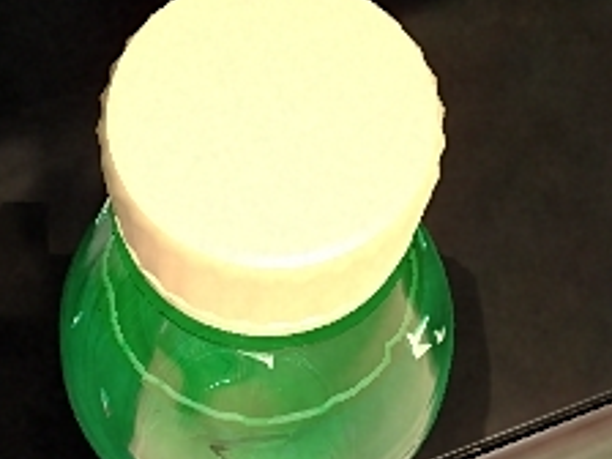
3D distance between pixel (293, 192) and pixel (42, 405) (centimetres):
24.8
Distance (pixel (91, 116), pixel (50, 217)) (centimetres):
4.0
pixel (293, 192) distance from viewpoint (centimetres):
8.0
